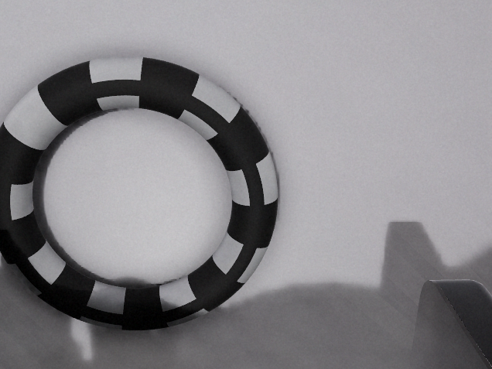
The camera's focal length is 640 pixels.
Where is the surface at <480, 56> left-right relative to the gripper fingers, and how far? I need it in centimeters.
right 6.5 cm

Please estimate how far the surface at <480, 56> lies ahead of the gripper tips along its pointing axis. I need it in centimeters.
4.9 cm

What vertical jog, in the gripper's own frame, puts the fingertips in line with the surface at <480, 56>? I need it in centimeters.
up 3.0 cm

